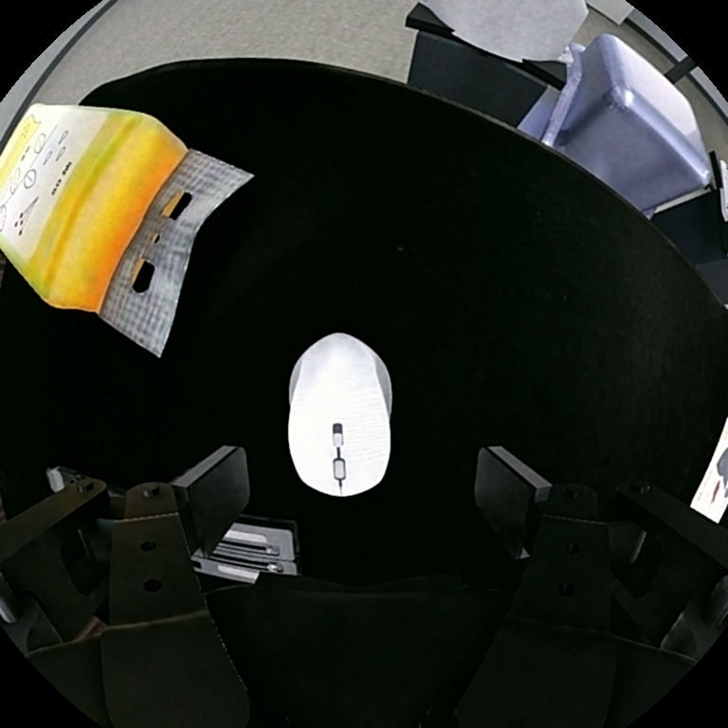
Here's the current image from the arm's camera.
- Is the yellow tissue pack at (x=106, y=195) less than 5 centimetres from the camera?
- No
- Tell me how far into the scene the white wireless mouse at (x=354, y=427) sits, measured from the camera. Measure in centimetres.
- 16.5 centimetres
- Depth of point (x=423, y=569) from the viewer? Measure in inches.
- 8.0 inches
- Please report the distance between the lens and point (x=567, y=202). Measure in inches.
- 7.4 inches
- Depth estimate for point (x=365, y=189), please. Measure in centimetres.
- 18.5 centimetres
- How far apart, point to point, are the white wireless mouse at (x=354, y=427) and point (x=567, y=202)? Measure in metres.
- 0.237 metres
